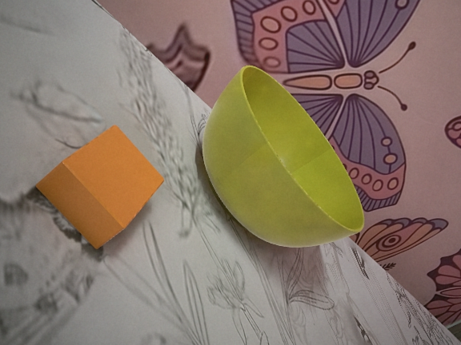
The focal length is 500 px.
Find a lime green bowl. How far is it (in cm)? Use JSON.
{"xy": [282, 160], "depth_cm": 33.6}
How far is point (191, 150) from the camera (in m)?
0.29
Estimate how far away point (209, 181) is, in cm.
27.9
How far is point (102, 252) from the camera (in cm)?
18.2
